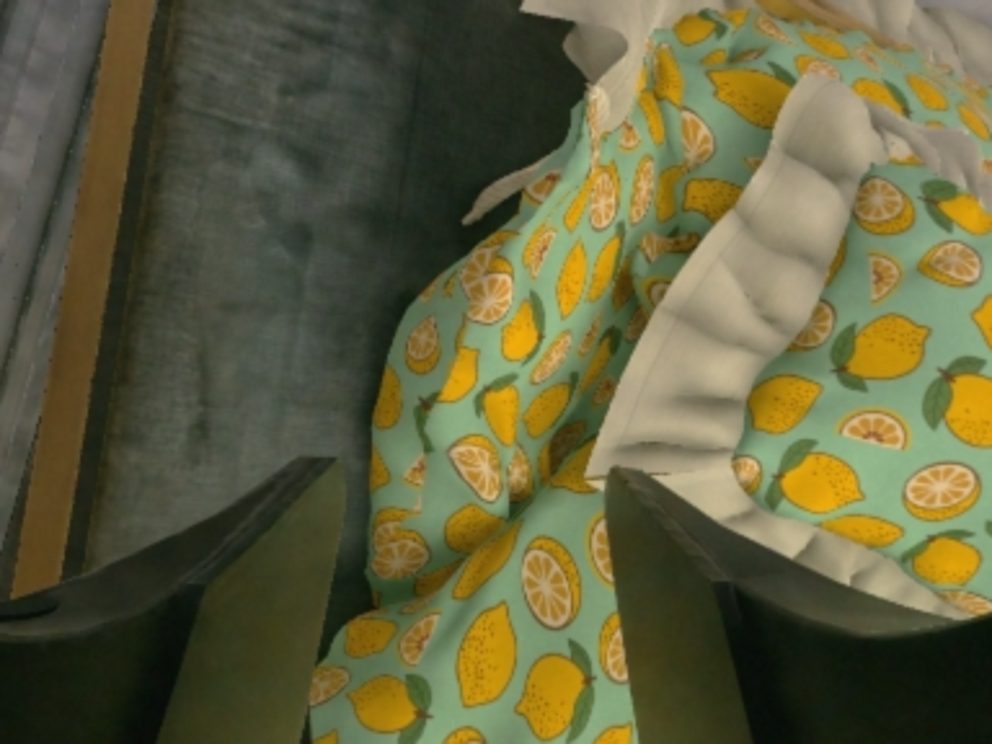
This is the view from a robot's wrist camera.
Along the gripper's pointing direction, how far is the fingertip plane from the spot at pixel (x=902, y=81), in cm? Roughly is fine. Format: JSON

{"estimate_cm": 22}

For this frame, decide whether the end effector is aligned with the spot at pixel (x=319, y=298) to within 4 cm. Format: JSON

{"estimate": false}

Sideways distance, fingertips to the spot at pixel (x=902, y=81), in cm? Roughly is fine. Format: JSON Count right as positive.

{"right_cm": 17}

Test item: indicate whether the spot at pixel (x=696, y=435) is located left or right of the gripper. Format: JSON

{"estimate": "right"}

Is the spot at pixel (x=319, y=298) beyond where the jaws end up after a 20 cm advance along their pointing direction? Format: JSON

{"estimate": false}

